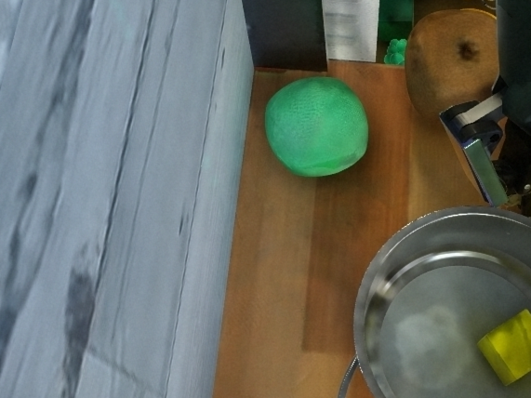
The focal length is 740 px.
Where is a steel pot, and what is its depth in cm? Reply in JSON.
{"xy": [428, 325], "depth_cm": 44.7}
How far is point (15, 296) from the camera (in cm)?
16.7
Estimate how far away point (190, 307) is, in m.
0.354
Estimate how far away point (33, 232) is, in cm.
17.4
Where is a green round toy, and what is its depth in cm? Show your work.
Position in the image: (318, 120)
Endpoints: (268, 142), (364, 110)
Size in pixels = √((364 − 268)² + (142 − 110)²) = 101 px
Actual size ≈ 6.2 cm
Depth = focal length × actual size ÷ size in pixels = 740 × 6.2 ÷ 101 = 45.4 cm
